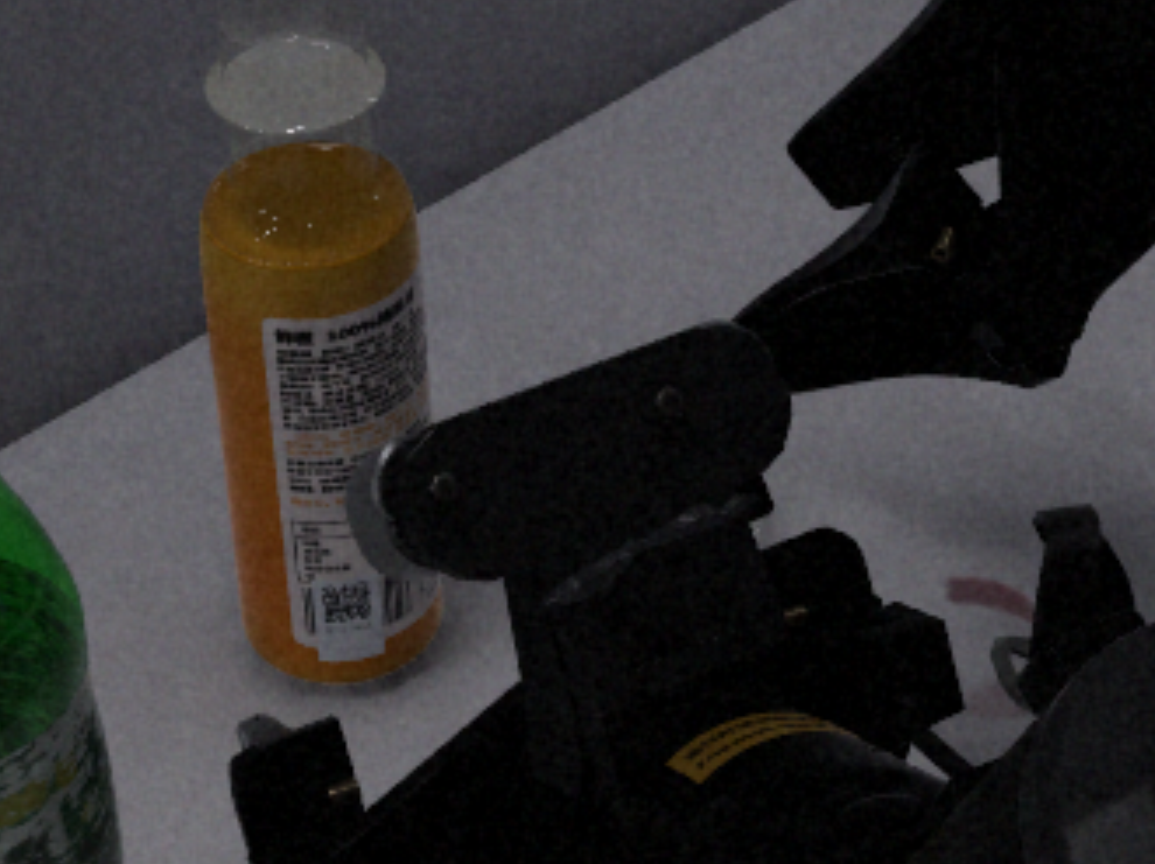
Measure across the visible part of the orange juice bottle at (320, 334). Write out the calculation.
Actual span ≈ 5.1 cm
Endpoints: (210, 342), (426, 327)
Span in pixels = √((426 − 210)² + (342 − 327)²) = 217 px
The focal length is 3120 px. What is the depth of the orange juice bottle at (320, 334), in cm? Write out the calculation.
Depth = focal length × actual span ÷ span in pixels = 3120 × 5.1 ÷ 217 = 73.3 cm
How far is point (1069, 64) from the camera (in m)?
0.64
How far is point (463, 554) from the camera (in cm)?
53.8
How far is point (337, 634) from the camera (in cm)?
77.9
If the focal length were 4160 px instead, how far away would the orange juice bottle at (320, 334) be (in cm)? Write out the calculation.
Depth = focal length × actual span ÷ span in pixels = 4160 × 5.1 ÷ 217 = 97.8 cm
